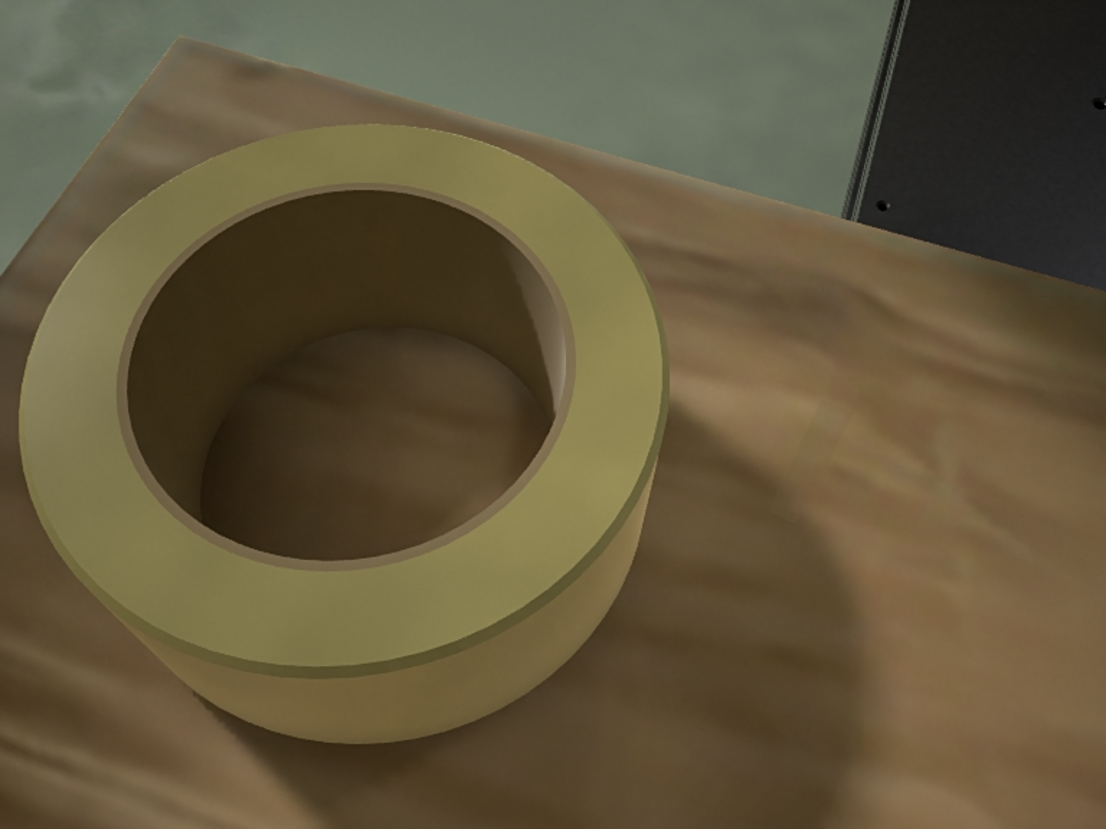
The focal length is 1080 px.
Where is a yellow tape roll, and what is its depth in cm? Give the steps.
Pixel: (360, 196)
Edges: (141, 198), (584, 641)
Size in pixels = sqrt((584 - 141)^2 + (641 - 198)^2) = 626 px
Real size: about 11.8 cm
Depth = focal length * real size / size in pixels = 1080 * 11.8 / 626 = 20.4 cm
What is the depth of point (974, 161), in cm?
76.9
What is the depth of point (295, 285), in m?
0.23
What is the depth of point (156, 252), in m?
0.20
